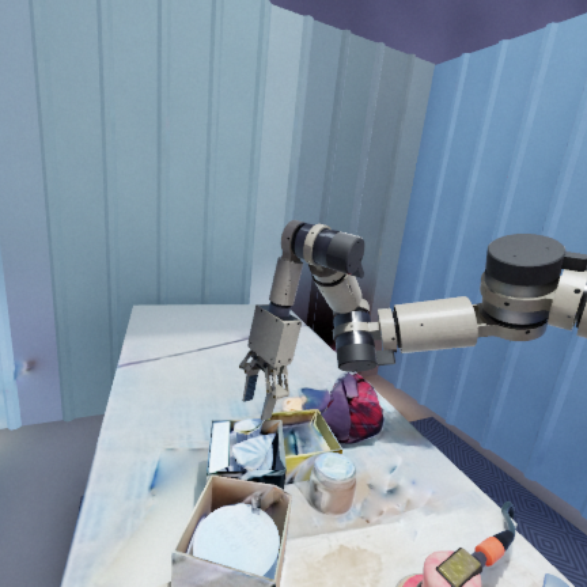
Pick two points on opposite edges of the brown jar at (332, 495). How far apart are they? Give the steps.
Real size ≈ 8.2 cm
Edges: (308, 489), (352, 500)
Size in pixels = √((352 − 308)² + (500 − 489)²) = 45 px
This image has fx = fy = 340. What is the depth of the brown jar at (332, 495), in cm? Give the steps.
Distance from the camera = focal length × real size ÷ size in pixels = 340 × 8.2 ÷ 45 = 62.0 cm
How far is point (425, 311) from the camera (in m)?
0.64
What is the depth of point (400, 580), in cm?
50.7
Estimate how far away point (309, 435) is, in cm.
77.7
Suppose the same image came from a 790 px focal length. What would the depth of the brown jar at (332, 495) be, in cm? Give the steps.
Distance from the camera = focal length × real size ÷ size in pixels = 790 × 8.2 ÷ 45 = 144.0 cm
